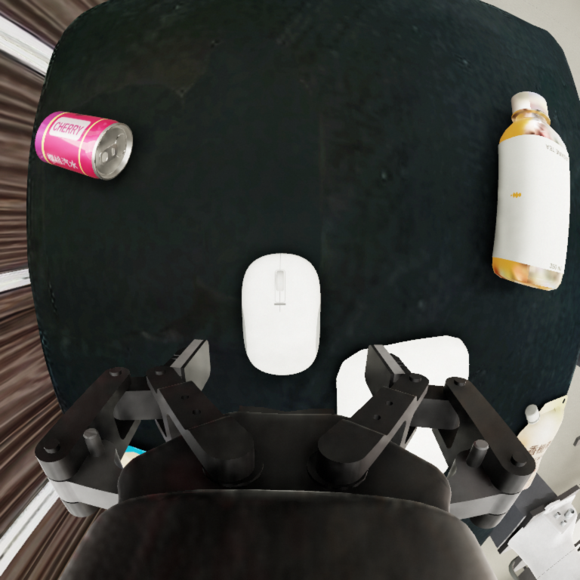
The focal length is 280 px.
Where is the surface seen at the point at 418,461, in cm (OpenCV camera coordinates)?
(3.3, 4.4, 5.9)

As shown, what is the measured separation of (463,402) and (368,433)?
47mm

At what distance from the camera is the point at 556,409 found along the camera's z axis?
0.824 feet

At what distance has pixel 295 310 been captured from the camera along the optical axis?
0.199m

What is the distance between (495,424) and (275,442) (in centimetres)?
6.9

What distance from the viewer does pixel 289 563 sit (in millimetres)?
17

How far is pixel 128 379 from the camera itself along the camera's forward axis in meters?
0.094

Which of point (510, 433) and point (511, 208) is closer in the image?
point (510, 433)

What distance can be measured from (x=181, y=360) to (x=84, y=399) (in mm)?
48

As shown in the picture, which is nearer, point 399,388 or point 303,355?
point 399,388

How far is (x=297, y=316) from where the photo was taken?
0.653 feet

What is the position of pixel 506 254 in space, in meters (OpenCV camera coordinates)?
(0.179, -0.029, 0.186)

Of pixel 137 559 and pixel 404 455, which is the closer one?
pixel 137 559

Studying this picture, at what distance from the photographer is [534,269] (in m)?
0.162

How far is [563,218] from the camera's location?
5.84 inches

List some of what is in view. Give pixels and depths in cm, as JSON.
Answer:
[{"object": "white computer mouse", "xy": [277, 331], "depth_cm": 19.9}, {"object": "red drink can", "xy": [72, 140], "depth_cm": 15.4}, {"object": "drink bottle", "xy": [530, 218], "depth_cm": 16.0}]

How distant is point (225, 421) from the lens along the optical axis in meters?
0.064

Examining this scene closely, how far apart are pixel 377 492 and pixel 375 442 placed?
0.040 feet
